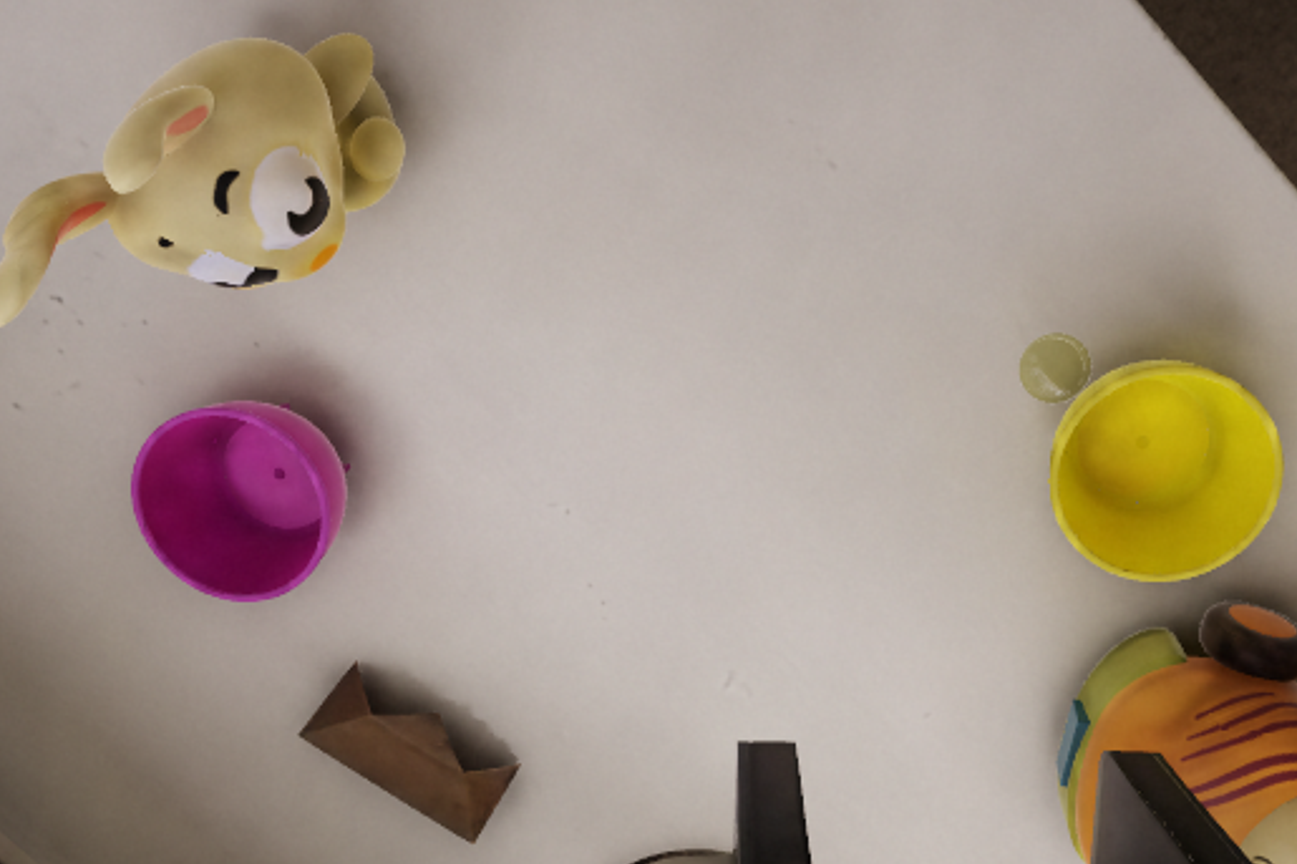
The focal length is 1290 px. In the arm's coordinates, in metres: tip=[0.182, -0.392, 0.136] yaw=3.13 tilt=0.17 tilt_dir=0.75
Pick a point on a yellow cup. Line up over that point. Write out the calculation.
Yellow cup: pixel (1189, 429)
Spot straight below the gripper: (911, 403)
Offset right in the picture ≈ 0.077 m
Offset up in the picture ≈ -0.002 m
Picture right, in the arm's axes = (cos(yaw), sin(yaw)) = (cos(3.13), sin(3.13)) = (-1.000, 0.012)
Picture up, in the arm's axes = (-sin(yaw), cos(yaw)) = (-0.012, -1.000)
Move = offset right · picture right + offset up · picture up = 0.077 · (-1.000, 0.012) + (-0.002) · (-0.012, -1.000) = (-0.077, 0.003) m
Target = tip + move = (0.182, -0.392) + (-0.077, 0.003) = (0.105, -0.389) m
Length of the move = √((-0.077)² + 0.003²) = 0.077 m
Lined up to begin with (within 0.02 m)? 0.077 ≥ 0.02, so no
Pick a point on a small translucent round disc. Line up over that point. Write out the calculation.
Small translucent round disc: pixel (1041, 366)
Spot straight below the gripper: (911, 403)
Offset right in the picture ≈ 0.034 m
Offset up in the picture ≈ 0.014 m
Picture right, in the arm's axes = (cos(yaw), sin(yaw)) = (cos(3.13), sin(3.13)) = (-1.000, 0.012)
Picture up, in the arm's axes = (-sin(yaw), cos(yaw)) = (-0.012, -1.000)
Move = offset right · picture right + offset up · picture up = 0.034 · (-1.000, 0.012) + 0.014 · (-0.012, -1.000) = (-0.034, -0.014) m
Target = tip + move = (0.182, -0.392) + (-0.034, -0.014) = (0.148, -0.406) m
Length of the move = √((-0.034)² + (-0.014)²) = 0.037 m
Lined up to begin with (within 0.02 m)? 0.037 ≥ 0.02, so no
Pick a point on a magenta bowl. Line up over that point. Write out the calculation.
Magenta bowl: pixel (288, 535)
Spot straight below the gripper: (911, 403)
Offset right in the picture ≈ -0.190 m
Offset up in the picture ≈ -0.052 m
Picture right, in the arm's axes = (cos(yaw), sin(yaw)) = (cos(3.13), sin(3.13)) = (-1.000, 0.012)
Picture up, in the arm's axes = (-sin(yaw), cos(yaw)) = (-0.012, -1.000)
Move = offset right · picture right + offset up · picture up = -0.190 · (-1.000, 0.012) + (-0.052) · (-0.012, -1.000) = (0.191, 0.050) m
Target = tip + move = (0.182, -0.392) + (0.191, 0.050) = (0.373, -0.342) m
Length of the move = √(0.191² + 0.050²) = 0.197 m
Lined up to begin with (within 0.02 m)? 0.197 ≥ 0.02, so no
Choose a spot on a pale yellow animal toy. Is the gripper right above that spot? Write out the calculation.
Pale yellow animal toy: pixel (258, 207)
Spot straight below the gripper: (911, 403)
Offset right in the picture ≈ -0.148 m
Offset up in the picture ≈ 0.059 m
Picture right, in the arm's axes = (cos(yaw), sin(yaw)) = (cos(3.13), sin(3.13)) = (-1.000, 0.012)
Picture up, in the arm's axes = (-sin(yaw), cos(yaw)) = (-0.012, -1.000)
Move = offset right · picture right + offset up · picture up = -0.148 · (-1.000, 0.012) + 0.059 · (-0.012, -1.000) = (0.147, -0.061) m
Target = tip + move = (0.182, -0.392) + (0.147, -0.061) = (0.329, -0.453) m
Length of the move = √(0.147² + (-0.061)²) = 0.159 m
Lined up (within 0.02 m)? 0.159 ≥ 0.02, so no
